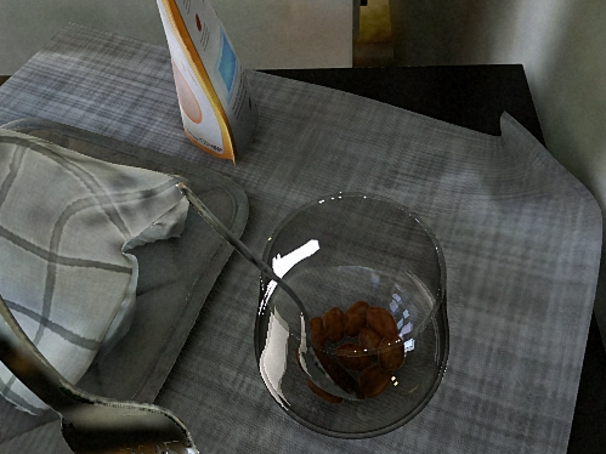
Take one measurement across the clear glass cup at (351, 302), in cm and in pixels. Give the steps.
Physical size: about 10.4 cm
Edges: (351, 191), (351, 439)
Size in pixels = 439 - 191 = 248 px
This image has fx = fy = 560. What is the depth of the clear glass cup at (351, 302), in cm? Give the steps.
Depth = focal length * physical size / size in pixels = 560 * 10.4 / 248 = 23.5 cm
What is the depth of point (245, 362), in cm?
30.4
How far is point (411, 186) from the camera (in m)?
0.368
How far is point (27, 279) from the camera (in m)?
0.274
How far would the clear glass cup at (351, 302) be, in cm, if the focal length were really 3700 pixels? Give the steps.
Depth = focal length * physical size / size in pixels = 3700 * 10.4 / 248 = 155.2 cm
